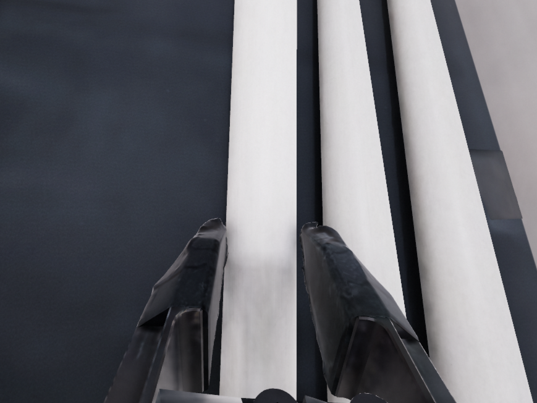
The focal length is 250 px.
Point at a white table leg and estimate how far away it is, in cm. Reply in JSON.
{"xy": [274, 254], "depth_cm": 9.6}
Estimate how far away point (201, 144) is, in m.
0.168
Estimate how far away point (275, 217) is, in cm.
10.0
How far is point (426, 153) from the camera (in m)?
0.169
